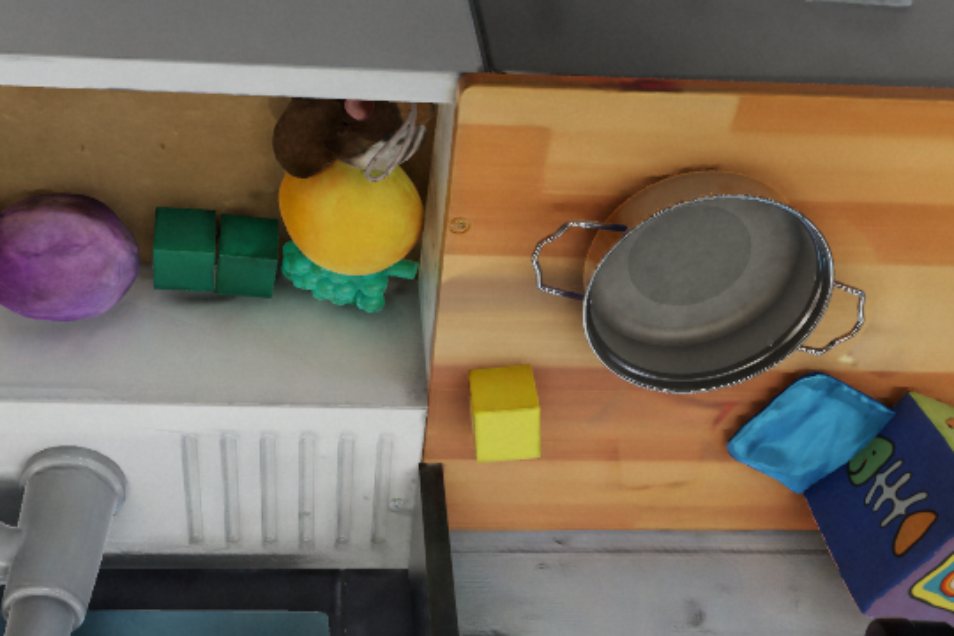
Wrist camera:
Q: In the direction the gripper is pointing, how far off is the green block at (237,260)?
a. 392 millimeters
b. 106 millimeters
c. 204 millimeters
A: a.
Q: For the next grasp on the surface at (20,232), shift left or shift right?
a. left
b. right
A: a.
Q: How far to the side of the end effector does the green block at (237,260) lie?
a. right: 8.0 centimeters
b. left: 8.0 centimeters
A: b.
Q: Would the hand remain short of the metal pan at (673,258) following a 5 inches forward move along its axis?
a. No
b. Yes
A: b.
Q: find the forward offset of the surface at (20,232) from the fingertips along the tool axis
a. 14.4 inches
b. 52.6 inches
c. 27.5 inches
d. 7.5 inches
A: a.
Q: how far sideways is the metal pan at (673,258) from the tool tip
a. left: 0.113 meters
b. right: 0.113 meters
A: b.
